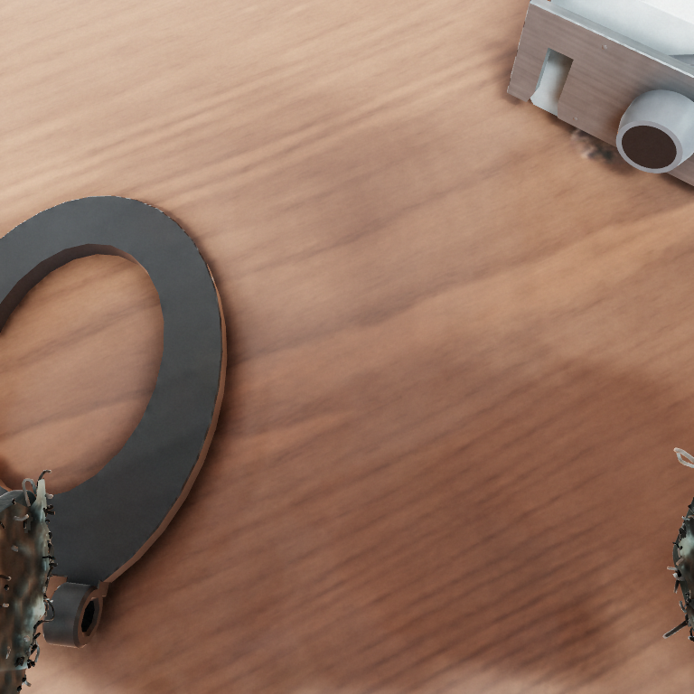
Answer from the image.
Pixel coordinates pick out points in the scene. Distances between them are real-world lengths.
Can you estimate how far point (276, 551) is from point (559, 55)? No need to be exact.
15 cm.
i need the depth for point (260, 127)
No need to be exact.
20 cm.
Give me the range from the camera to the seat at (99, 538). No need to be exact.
15 cm.
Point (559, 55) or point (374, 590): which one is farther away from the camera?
Point (559, 55).
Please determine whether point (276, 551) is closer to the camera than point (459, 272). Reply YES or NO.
YES.
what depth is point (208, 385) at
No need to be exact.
17 cm.
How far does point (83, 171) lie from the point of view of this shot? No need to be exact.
20 cm.
